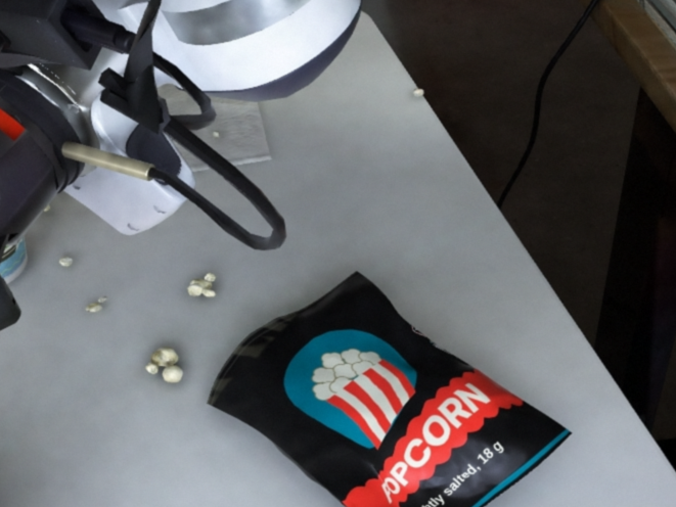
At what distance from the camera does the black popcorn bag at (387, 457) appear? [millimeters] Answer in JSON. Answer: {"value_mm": 494}
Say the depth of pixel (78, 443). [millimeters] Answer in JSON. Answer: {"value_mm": 551}
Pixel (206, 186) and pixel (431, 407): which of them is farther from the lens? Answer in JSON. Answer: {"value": "pixel (206, 186)"}
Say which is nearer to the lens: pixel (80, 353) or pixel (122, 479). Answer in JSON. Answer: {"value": "pixel (122, 479)"}
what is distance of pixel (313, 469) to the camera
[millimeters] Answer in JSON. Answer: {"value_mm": 495}
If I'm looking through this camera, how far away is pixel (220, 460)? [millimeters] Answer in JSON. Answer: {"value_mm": 536}
